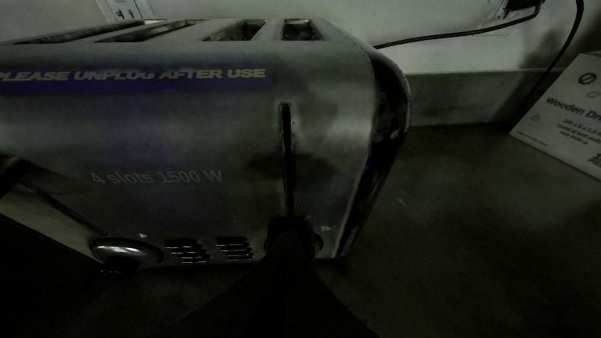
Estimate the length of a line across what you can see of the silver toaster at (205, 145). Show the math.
Actual size: about 22.0 cm
Edge pixels: (205, 18), (206, 264)
Apparent size = sqrt((206 - 205)^2 + (264 - 18)^2) = 246 px
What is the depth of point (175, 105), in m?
0.082
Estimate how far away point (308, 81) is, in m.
0.085
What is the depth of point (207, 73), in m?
0.084
